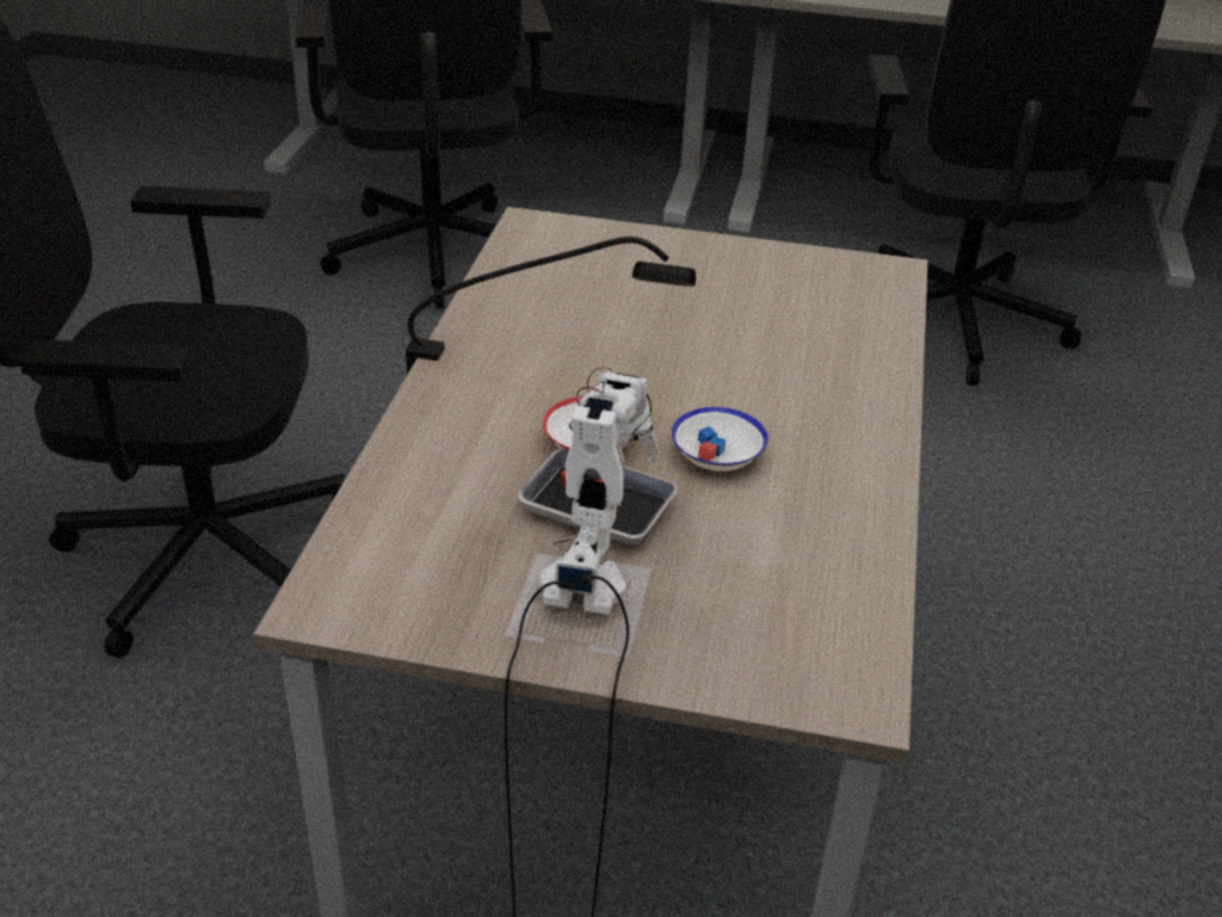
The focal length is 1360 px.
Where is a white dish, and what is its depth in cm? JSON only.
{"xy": [729, 424], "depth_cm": 203.4}
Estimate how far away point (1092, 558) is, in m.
2.989
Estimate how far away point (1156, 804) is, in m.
2.450
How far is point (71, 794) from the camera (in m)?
2.382
